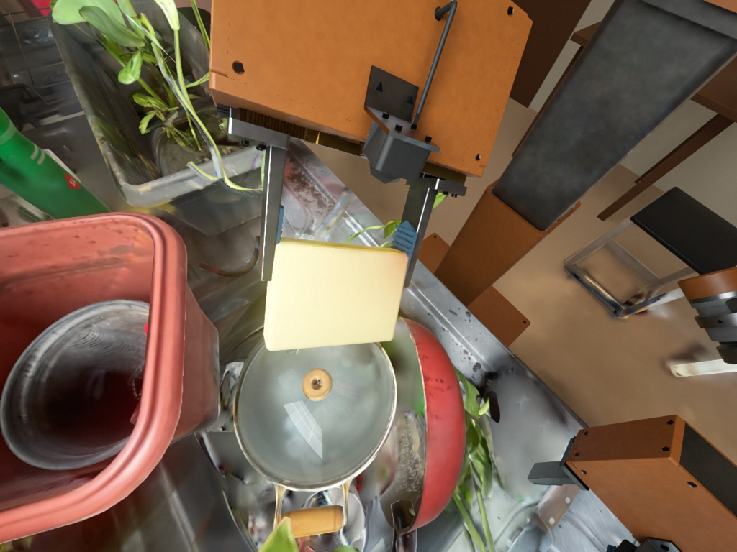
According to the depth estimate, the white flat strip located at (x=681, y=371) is 125 cm from the camera.
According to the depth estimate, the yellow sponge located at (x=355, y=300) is 18 cm from the camera.
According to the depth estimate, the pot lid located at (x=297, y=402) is 34 cm from the camera.
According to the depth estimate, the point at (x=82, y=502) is 16 cm from the camera.
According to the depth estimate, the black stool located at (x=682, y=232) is 114 cm from the camera.
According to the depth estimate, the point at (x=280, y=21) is 11 cm from the camera.
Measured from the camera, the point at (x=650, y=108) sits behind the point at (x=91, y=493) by 14 cm.
